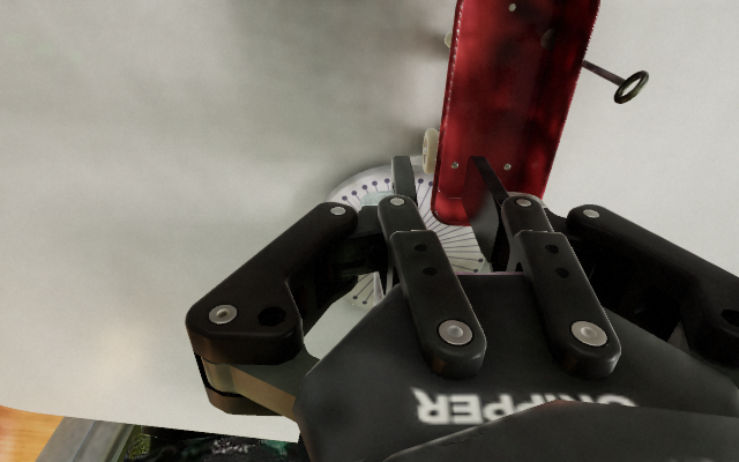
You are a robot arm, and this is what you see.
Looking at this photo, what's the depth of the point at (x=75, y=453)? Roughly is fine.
about 0.78 meters

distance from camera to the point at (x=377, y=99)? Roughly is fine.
about 0.20 meters

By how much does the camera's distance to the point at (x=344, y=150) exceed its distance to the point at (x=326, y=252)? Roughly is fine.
about 0.09 meters

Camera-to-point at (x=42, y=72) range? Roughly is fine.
about 0.19 meters

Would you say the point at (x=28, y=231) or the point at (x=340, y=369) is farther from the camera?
the point at (x=28, y=231)

